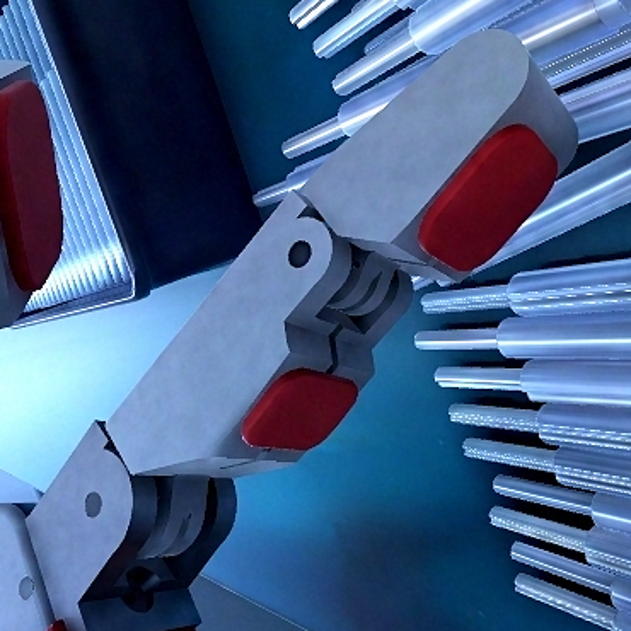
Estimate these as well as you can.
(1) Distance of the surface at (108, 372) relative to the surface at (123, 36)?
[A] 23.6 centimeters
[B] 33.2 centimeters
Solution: B
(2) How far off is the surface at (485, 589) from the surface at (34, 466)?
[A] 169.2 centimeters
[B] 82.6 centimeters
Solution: B
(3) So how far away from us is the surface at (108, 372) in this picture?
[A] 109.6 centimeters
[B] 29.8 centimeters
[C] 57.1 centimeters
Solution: C
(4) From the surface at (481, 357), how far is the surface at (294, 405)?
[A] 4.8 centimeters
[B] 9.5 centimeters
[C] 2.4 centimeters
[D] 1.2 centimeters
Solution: B
